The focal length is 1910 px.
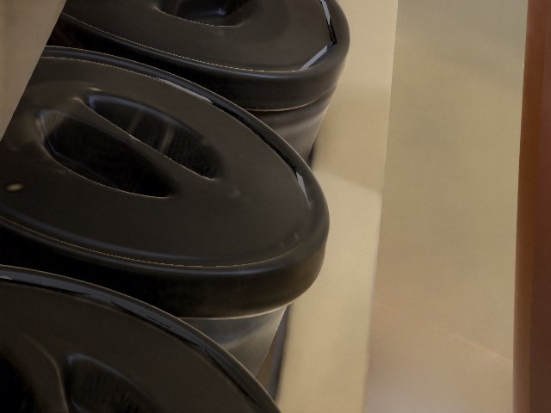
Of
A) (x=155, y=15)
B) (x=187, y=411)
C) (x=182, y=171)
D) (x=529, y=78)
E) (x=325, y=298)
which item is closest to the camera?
(x=187, y=411)

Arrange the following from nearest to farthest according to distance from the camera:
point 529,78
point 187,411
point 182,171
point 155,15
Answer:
point 187,411, point 182,171, point 155,15, point 529,78

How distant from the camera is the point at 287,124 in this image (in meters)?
0.56

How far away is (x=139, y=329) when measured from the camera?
420 mm

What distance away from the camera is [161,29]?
54.6cm

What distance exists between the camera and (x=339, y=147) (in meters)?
0.59

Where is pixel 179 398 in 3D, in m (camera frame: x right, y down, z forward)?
(-0.020, 0.040, 0.400)

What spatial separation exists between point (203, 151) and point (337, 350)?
0.206ft

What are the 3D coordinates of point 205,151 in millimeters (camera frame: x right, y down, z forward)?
(-18, -14, 492)

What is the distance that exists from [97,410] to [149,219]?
0.06m

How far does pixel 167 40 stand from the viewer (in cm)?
54.2

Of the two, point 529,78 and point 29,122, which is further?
point 529,78

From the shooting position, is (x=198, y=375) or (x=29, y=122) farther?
(x=29, y=122)

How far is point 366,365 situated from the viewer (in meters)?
0.50

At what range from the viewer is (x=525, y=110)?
60.5cm

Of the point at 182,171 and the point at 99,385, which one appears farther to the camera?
the point at 182,171

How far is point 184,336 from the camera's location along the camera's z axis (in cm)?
42.3

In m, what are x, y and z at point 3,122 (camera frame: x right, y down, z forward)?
(-0.027, -0.008, 0.188)

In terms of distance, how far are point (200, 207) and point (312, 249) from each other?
0.03 metres

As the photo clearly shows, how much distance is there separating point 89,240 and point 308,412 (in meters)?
0.07

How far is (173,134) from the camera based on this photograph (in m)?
0.50

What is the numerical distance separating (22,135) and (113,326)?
0.07 m

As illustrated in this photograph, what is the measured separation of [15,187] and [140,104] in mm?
64
